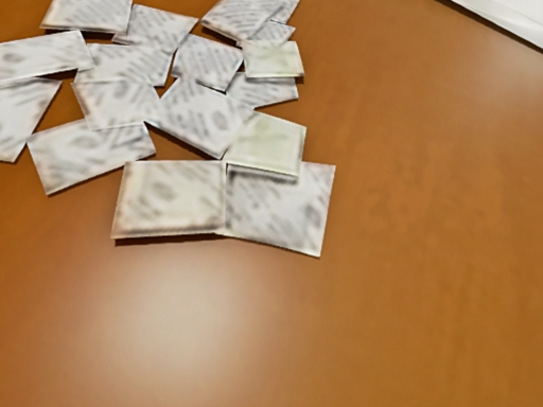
How far off is pixel (170, 207) from whoever took this picture? Answer in centimetres.
Answer:
14.6 cm
distance from camera to pixel (256, 179)? Answer in centimetres.
Answer:
15.7 cm
How far from the camera would you say pixel (101, 152) is? Answer in centimetres.
Answer:
15.6 cm
